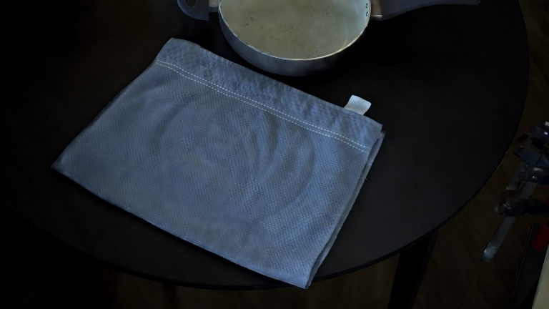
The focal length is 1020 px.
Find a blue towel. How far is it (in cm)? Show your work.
Position in the image: (259, 136)
Edge pixels: (115, 96), (352, 205)
Span in pixels = √((352 - 115)² + (205 - 96)²) = 261 px
True span ≈ 43.5 cm
Distance = focal length · true span / span in pixels = 1020 · 43.5 / 261 = 170.0 cm
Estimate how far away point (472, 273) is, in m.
2.419
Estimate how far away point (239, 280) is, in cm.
155.0
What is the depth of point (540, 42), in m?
2.826
